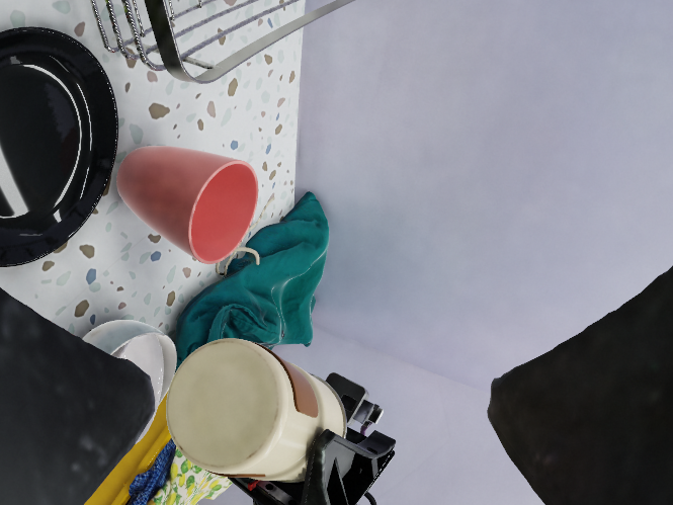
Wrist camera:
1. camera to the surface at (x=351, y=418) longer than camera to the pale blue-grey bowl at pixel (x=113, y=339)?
yes
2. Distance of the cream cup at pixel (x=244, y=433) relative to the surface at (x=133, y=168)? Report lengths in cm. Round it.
20 centimetres
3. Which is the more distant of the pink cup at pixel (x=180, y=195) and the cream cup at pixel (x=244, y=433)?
the pink cup
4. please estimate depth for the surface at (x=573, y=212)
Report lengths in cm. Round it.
41 centimetres
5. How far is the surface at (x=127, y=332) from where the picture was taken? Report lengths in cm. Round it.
23 centimetres
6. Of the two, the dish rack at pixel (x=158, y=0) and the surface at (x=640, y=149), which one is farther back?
the surface at (x=640, y=149)
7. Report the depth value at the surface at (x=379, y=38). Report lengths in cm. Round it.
38 centimetres
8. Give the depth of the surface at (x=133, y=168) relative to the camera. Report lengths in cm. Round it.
21 centimetres
